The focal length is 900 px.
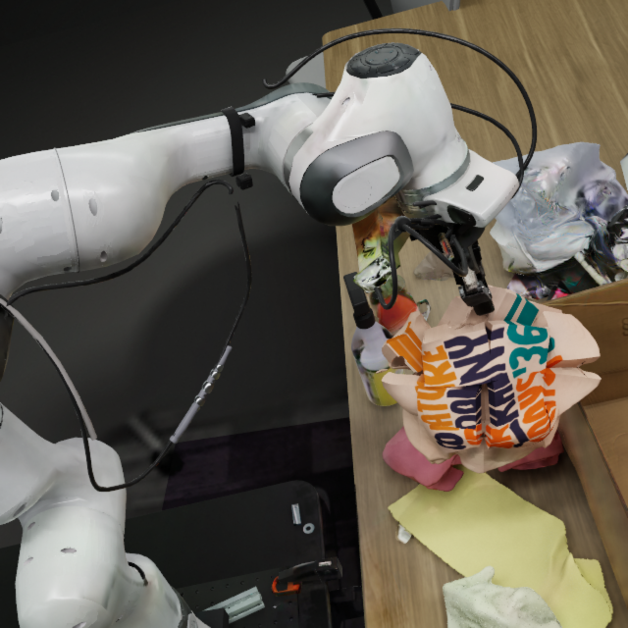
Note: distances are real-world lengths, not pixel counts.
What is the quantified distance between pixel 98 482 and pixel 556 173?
103.8 centimetres

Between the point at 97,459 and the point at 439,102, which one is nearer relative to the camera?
the point at 439,102

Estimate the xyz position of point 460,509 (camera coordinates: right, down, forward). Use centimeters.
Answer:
(23.0, 30.7, 141.8)

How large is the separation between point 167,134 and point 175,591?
604 millimetres

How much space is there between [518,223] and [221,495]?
1243 mm

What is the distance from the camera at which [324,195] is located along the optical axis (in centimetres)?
84.7

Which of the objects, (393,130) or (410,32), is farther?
(410,32)

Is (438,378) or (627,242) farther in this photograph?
(627,242)

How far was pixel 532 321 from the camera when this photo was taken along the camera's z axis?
43.90 inches

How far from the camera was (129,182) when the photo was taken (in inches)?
30.77

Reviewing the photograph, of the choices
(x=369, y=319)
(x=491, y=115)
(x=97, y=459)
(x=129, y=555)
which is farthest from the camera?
(x=491, y=115)

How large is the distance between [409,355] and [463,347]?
7.3 centimetres

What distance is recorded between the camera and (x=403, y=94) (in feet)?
2.72

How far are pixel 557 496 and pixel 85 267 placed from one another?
890 millimetres

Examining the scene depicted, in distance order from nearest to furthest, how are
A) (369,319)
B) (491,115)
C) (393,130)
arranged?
(393,130) < (369,319) < (491,115)

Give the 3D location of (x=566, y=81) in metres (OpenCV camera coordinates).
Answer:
(0.631, -0.579, 2.258)

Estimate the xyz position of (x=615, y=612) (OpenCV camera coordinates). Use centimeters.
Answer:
(41.3, 40.9, 123.9)

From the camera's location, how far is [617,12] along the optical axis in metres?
2.44

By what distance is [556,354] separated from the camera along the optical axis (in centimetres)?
108.8

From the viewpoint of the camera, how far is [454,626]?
1245 millimetres

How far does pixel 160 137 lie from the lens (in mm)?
862

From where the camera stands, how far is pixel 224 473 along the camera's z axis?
2562 mm

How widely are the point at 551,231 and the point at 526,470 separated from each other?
18.40 inches
